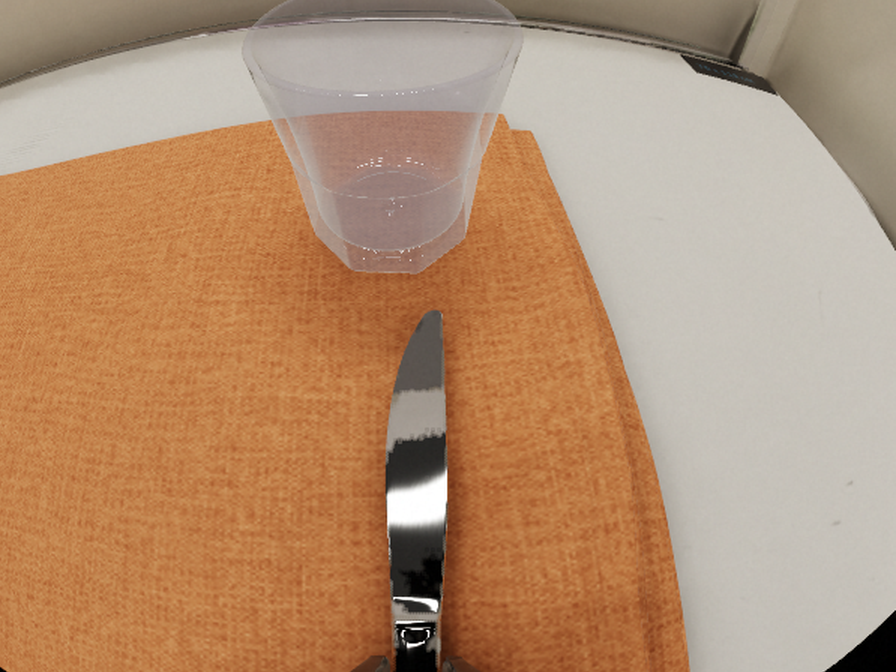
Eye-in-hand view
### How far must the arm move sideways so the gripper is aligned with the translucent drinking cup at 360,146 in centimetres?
left 1.5 centimetres

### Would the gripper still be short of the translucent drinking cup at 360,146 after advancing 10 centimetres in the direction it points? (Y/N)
N

